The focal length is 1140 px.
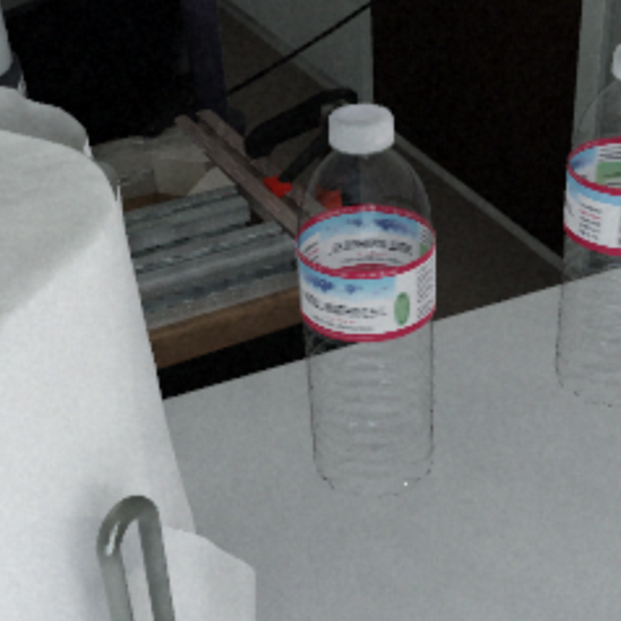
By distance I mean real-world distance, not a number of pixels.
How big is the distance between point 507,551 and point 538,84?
175.8cm

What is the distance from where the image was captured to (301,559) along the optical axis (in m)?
0.54

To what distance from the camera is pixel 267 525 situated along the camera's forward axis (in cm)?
56.3

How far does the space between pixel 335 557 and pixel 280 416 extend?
11.8 cm

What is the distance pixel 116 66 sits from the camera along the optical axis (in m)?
1.03

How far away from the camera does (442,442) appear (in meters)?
0.61

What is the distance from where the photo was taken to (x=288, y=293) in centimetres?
82.3

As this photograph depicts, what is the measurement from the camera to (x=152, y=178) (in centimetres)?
96.7

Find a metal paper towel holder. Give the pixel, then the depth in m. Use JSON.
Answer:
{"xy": [150, 546], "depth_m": 0.228}

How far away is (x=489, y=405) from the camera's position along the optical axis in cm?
63.6

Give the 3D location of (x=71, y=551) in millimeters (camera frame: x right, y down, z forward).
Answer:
(-47, 48, 226)

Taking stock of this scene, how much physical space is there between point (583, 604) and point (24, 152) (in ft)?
1.16

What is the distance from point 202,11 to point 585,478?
1.932 ft

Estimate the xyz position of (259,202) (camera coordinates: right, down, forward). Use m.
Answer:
(-0.037, -0.081, 0.867)

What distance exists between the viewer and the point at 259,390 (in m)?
0.66
